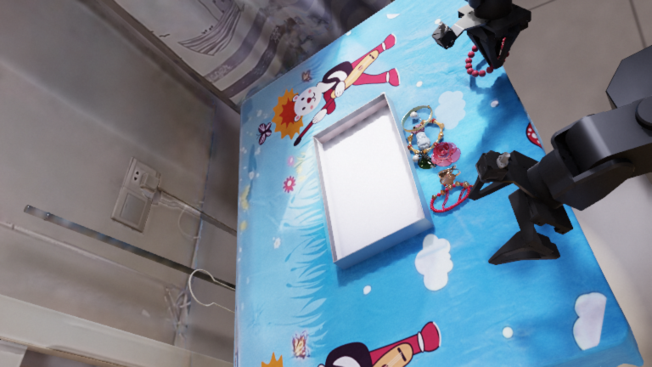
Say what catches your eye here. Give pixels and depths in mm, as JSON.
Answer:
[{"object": "red cord bracelet", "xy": [459, 183], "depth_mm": 802}, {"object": "shallow rectangular tray", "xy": [384, 180], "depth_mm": 905}, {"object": "dark red bead bracelet", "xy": [475, 72], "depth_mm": 861}, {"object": "red rose", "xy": [450, 155], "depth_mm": 831}]

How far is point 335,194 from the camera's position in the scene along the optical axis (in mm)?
961

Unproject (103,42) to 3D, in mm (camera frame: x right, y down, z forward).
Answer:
(-596, -377, 1346)

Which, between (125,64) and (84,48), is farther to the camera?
(125,64)

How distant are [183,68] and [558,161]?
1206 millimetres

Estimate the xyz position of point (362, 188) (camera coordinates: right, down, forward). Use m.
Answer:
(0.067, 0.009, 0.929)

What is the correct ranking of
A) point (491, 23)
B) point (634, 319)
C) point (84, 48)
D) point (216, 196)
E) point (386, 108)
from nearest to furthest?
1. point (491, 23)
2. point (386, 108)
3. point (634, 319)
4. point (84, 48)
5. point (216, 196)

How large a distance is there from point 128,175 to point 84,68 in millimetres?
293

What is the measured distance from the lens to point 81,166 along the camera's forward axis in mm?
1214

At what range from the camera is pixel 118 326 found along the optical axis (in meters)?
1.197

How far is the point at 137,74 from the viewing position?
1412 mm

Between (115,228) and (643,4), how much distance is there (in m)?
1.598

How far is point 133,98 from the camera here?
1.384 metres

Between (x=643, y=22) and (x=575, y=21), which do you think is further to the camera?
(x=575, y=21)

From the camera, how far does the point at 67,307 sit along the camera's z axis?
111.1 centimetres

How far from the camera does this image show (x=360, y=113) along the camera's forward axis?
39.35 inches

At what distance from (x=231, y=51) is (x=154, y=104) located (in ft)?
1.067

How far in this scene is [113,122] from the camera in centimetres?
131.3
